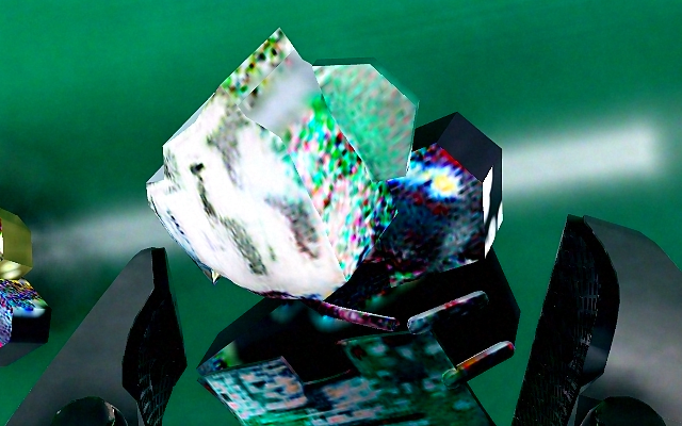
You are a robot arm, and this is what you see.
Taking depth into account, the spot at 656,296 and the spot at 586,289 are 1.0 cm apart.
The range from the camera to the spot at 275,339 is 13.2 cm.
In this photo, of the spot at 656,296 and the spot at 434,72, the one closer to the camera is the spot at 656,296.
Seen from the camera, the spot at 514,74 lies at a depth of 18.8 cm.
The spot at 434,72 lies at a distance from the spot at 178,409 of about 14.7 cm.
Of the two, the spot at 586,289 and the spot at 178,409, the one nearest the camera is the spot at 586,289.
